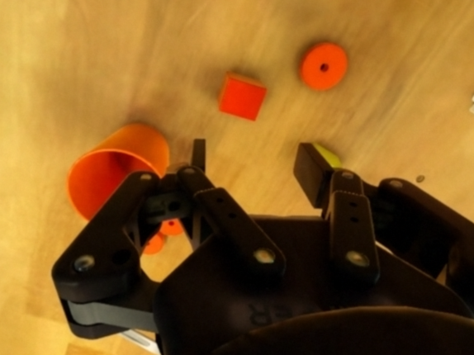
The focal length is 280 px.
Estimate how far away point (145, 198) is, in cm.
10.9
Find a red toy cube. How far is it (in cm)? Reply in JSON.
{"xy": [244, 98], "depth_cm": 22.8}
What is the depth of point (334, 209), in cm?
9.7
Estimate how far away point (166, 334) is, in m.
0.07
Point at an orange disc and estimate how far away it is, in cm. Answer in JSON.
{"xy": [323, 81], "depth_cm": 24.2}
